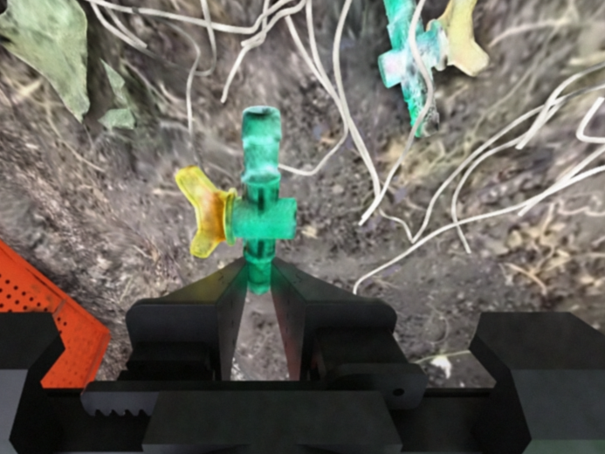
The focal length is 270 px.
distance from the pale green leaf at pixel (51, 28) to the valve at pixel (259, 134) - 18.5 centimeters
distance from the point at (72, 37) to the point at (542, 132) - 32.4 centimeters
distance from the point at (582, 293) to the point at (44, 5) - 47.6 centimeters
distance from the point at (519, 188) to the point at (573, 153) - 3.4 centimeters
